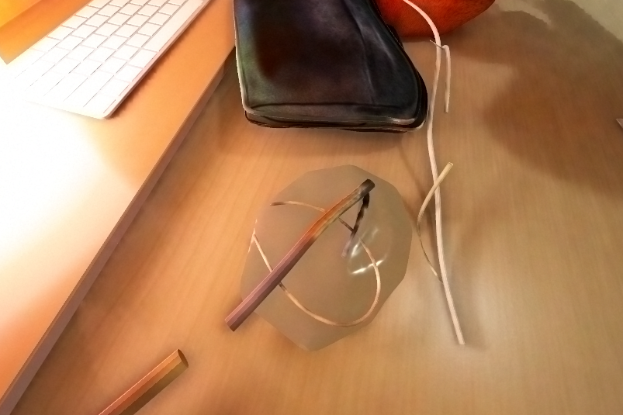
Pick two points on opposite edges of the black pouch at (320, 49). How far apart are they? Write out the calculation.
Actual span ≈ 14.8 cm
Endpoints: (235, 46), (407, 53)
Span in pixels = √((407 − 235)² + (53 − 46)²) = 172 px
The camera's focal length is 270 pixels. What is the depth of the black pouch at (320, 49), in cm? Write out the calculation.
Depth = focal length × actual span ÷ span in pixels = 270 × 14.8 ÷ 172 = 23.2 cm
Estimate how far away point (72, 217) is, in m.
0.175
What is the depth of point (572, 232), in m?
0.196
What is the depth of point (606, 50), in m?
0.309
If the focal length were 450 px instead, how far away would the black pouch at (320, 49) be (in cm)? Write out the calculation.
Depth = focal length × actual span ÷ span in pixels = 450 × 14.8 ÷ 172 = 38.7 cm
